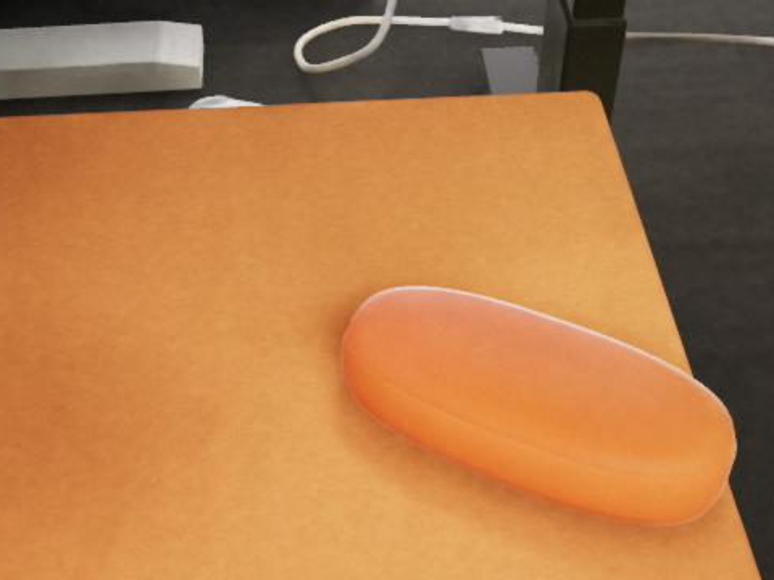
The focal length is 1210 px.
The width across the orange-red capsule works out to 3.9 centimetres.
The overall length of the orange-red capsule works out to 8.4 centimetres.
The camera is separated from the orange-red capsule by 25.6 centimetres.
